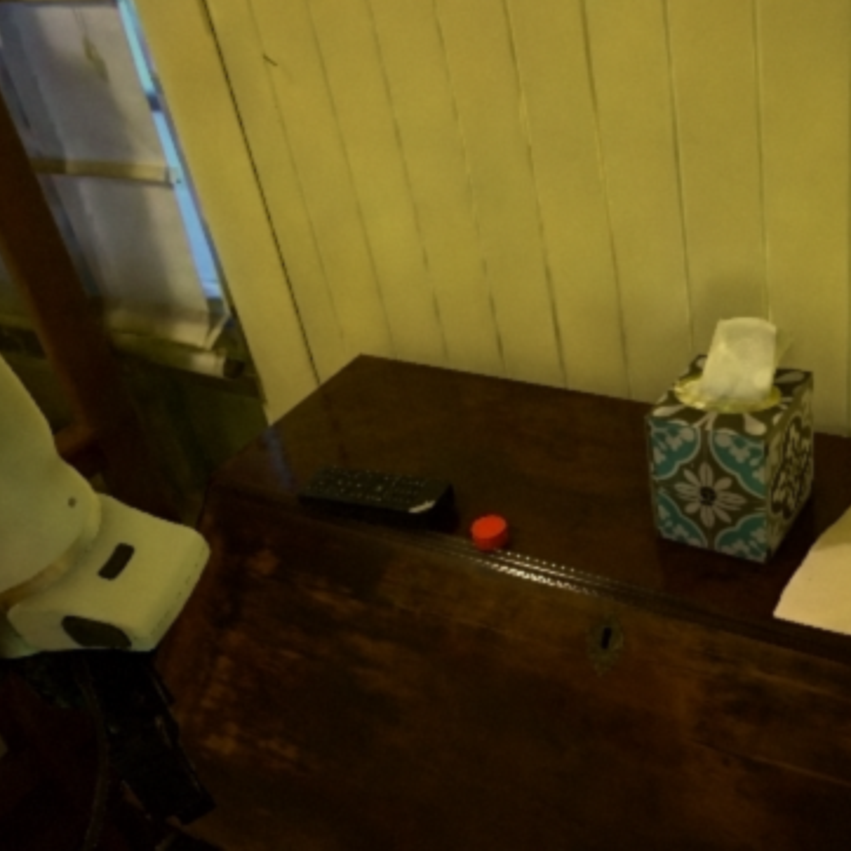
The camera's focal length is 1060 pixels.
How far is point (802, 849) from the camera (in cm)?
79.5
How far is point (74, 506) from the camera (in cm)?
51.6
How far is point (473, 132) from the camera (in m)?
1.10
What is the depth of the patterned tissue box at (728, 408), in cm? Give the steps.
Actual size ~ 20.4 cm
Edges: (728, 319), (728, 554)
Size in pixels = 554 - 319 = 235 px
Distance from the camera = focal length * actual size / size in pixels = 1060 * 20.4 / 235 = 92.0 cm
